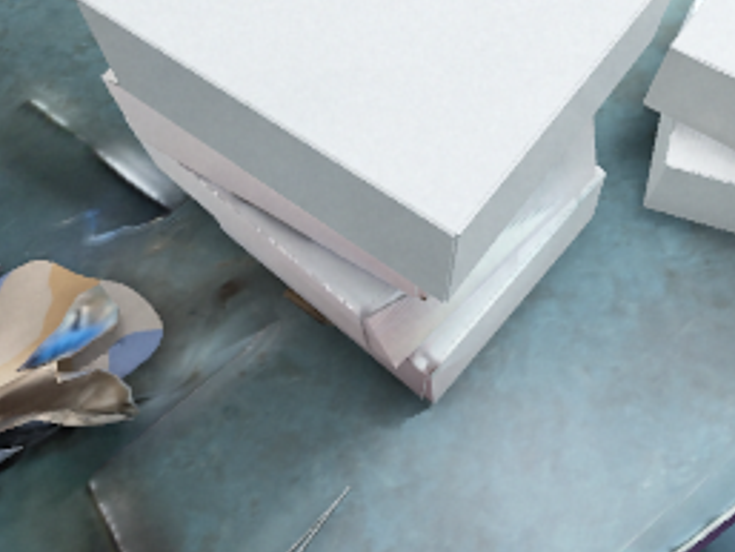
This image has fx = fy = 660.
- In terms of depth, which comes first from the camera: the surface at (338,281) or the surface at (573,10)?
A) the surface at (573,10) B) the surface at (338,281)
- A
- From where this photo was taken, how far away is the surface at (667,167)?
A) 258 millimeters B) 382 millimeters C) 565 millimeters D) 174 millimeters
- B
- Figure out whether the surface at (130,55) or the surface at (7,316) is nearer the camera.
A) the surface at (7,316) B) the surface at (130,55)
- B
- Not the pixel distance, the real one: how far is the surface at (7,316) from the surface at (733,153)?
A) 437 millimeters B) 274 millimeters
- A
